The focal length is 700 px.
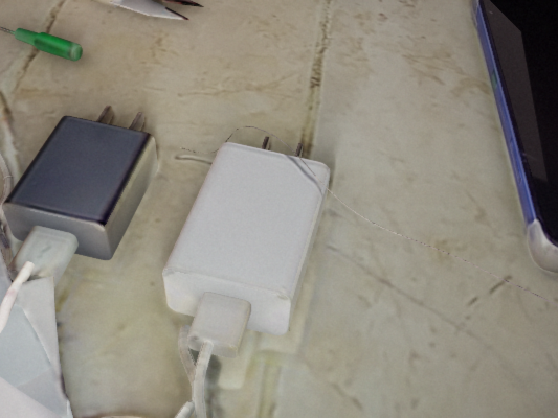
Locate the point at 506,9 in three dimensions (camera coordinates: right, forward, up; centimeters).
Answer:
(10.7, 32.7, 9.4)

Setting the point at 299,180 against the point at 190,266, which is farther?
the point at 299,180

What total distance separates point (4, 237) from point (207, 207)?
0.07 m

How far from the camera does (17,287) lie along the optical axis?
211 mm

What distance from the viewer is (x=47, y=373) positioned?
0.657ft

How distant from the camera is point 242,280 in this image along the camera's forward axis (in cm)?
20.4

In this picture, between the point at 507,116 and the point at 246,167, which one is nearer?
the point at 246,167

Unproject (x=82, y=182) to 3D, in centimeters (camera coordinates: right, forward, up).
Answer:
(-6.5, 23.2, 0.9)

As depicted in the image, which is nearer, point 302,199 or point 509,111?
point 302,199

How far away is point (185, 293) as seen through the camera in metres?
0.21

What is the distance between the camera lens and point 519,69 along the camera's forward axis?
0.30 meters

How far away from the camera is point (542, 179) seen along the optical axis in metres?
0.25

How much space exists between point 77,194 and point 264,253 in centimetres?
6.5

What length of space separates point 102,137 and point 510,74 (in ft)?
0.56

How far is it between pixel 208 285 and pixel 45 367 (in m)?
0.05

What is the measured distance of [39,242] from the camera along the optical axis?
225 mm

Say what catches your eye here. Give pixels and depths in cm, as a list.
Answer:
- black charger plug (62, 188): 23.0 cm
- white charger plug (227, 260): 20.9 cm

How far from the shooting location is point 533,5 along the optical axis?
33.1 cm
